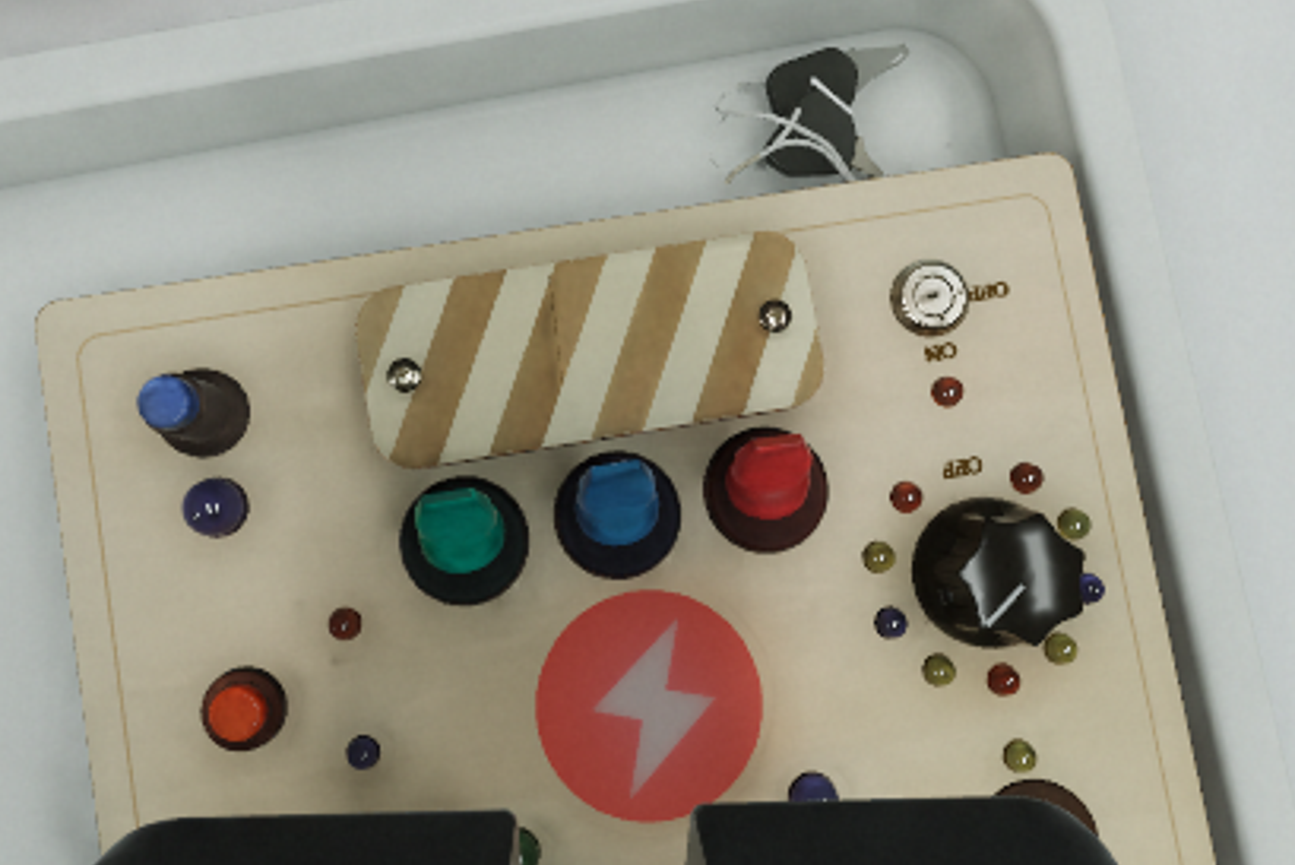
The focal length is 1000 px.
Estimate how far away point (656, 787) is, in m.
0.176
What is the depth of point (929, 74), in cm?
22.0
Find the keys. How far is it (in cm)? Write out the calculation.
Location: (815, 87)
Opposite edges: (810, 54), (810, 176)
Size in pixels = 176 - 54 = 122 px
Actual size ~ 2.6 cm
Depth = focal length * actual size / size in pixels = 1000 * 2.6 / 122 = 21.3 cm
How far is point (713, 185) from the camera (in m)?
0.216
